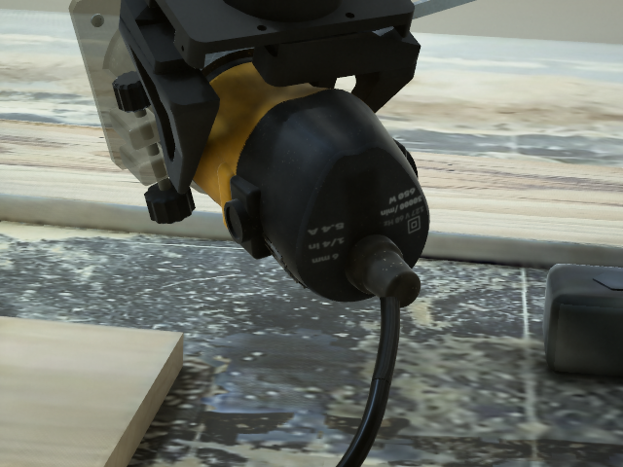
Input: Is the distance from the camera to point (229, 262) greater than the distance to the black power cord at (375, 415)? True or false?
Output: True.
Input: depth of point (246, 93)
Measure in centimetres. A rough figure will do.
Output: 72 cm.
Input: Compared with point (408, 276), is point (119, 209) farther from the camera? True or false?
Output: True.
